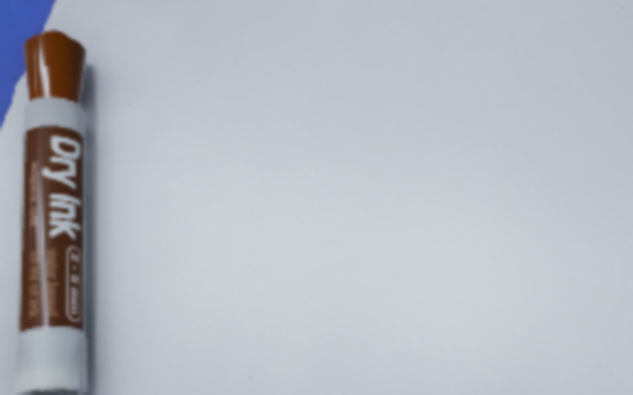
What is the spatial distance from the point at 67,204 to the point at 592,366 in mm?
161

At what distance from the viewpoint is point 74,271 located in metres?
0.24

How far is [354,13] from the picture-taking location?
280 millimetres

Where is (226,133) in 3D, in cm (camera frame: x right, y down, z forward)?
(-2.8, -2.0, 26.8)

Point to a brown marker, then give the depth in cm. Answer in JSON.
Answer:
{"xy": [42, 302], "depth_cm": 23.4}

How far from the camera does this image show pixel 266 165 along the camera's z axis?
0.857ft

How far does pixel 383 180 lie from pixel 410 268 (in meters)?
0.03

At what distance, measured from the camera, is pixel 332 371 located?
9.03 inches

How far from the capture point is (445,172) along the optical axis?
25.0 cm

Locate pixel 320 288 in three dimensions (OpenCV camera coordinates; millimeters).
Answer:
(2, 28, 241)

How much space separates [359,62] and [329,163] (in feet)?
0.13

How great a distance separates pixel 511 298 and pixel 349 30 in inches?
4.30

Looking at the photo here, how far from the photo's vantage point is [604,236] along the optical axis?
0.761ft

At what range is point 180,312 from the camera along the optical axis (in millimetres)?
245

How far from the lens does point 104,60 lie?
28.8 centimetres
